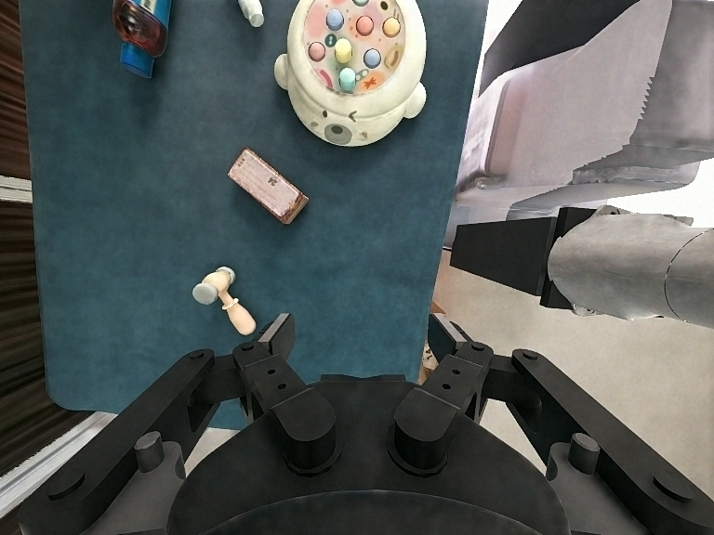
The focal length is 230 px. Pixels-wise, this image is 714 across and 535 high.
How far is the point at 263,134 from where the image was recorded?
0.375 meters

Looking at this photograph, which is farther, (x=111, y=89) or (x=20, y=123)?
(x=20, y=123)

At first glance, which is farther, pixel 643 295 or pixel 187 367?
pixel 643 295

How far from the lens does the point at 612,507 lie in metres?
0.050

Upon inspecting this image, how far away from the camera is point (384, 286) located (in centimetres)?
41.0

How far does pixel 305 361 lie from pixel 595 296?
47.8 centimetres

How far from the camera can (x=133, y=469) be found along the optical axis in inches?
2.23

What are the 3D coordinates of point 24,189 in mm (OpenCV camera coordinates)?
(-678, -158, 470)

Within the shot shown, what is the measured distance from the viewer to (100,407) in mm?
450

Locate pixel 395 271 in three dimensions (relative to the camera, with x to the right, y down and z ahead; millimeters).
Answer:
(68, 7, 406)

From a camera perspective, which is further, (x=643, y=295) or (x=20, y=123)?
(x=20, y=123)

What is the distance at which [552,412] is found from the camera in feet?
0.236

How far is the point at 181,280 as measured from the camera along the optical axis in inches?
16.19

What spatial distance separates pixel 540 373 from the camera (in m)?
0.083

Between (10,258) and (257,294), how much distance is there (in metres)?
0.493

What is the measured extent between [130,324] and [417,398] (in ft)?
1.870

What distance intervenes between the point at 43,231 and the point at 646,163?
106.2 cm

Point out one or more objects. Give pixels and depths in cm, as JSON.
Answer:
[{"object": "mallet", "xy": [238, 313], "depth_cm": 38.4}]
